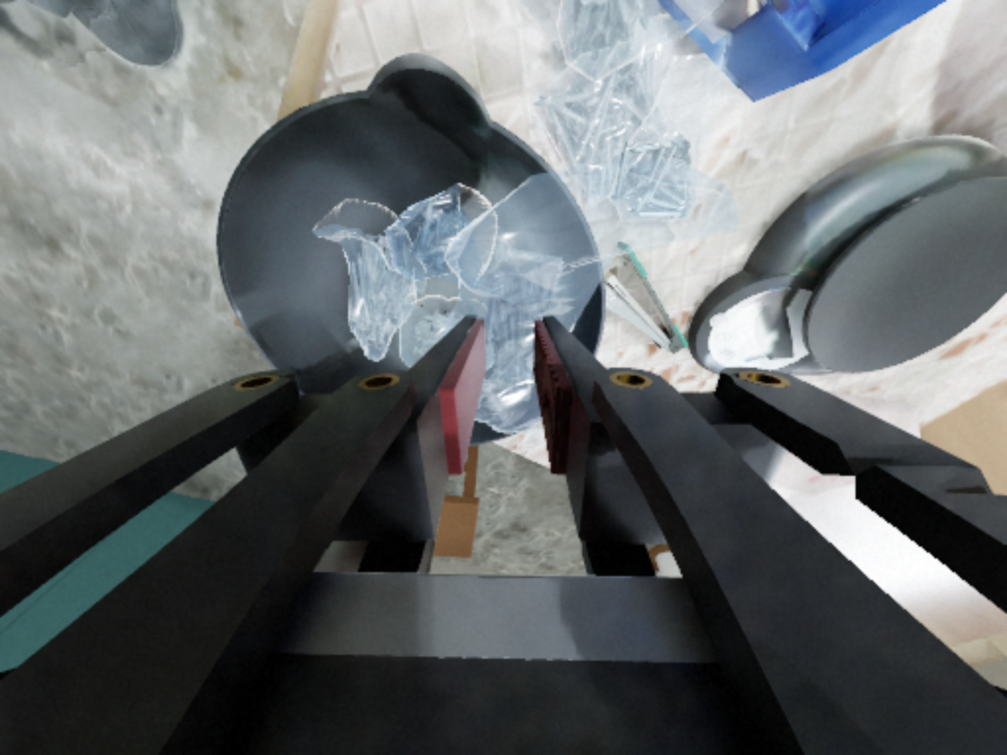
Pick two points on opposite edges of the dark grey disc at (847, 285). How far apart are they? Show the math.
Physical size ≈ 13.2 cm
Endpoints: (847, 163), (847, 373)
Size in the image = 373 - 163 = 210 px
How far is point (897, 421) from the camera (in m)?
0.286
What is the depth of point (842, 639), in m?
0.015
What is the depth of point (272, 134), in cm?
11.5
